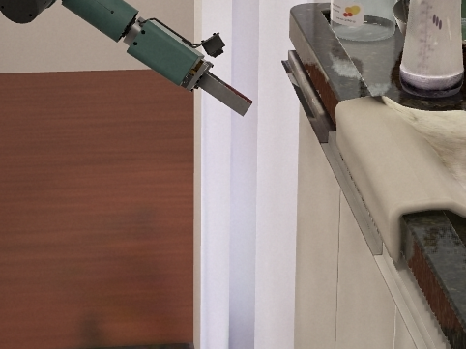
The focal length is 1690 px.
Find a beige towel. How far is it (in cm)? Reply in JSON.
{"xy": [437, 175], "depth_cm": 162.4}
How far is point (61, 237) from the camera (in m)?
3.708
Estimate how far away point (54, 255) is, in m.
3.616
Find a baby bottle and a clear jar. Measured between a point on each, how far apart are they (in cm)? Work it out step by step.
Baby bottle: pixel (424, 46), depth: about 189.6 cm
Clear jar: pixel (375, 21), depth: about 210.1 cm
Difference in the image plane: about 5.9 cm
Depth difference = 210.1 - 189.6 = 20.5 cm
Total distance = sqrt(difference in the image plane^2 + depth difference^2) = sqrt(5.9^2 + 20.5^2) = 21.3 cm
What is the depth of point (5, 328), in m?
3.293
